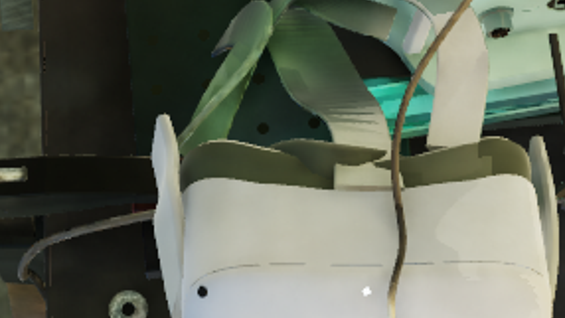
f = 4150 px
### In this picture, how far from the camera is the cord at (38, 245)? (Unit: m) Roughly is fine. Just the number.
2.0

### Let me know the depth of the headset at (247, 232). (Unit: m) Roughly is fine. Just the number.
1.8

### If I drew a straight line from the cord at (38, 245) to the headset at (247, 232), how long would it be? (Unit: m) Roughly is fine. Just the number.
0.2

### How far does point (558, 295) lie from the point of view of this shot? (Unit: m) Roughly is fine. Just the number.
2.0

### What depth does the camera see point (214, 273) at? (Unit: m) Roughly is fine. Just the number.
1.8

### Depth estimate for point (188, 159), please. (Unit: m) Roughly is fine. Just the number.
1.9

